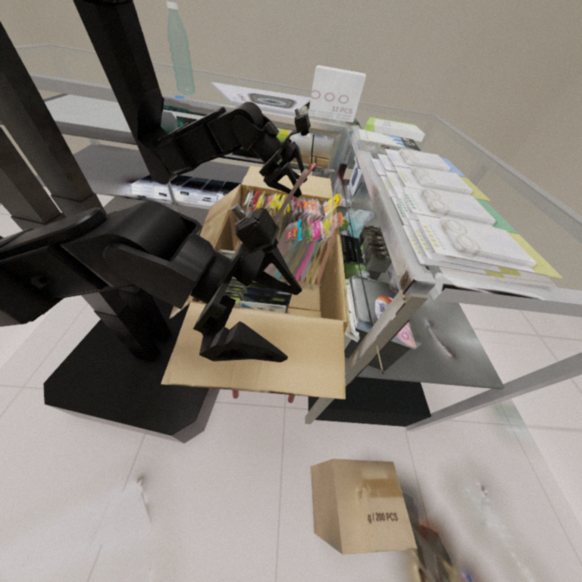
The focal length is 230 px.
which is nearer, the flat white packages at pixel column 446, row 234 or the cardboard box at pixel column 371, row 498

Going with the flat white packages.

How far off is the white box at pixel column 327, row 100 from whoever took this picture?

It's roughly 0.819 metres from the lens.

What is the true 3D distance from the translucent green bottle at pixel column 185, row 68 to the flat white packages at pixel column 446, row 234?

I get 0.970 metres.

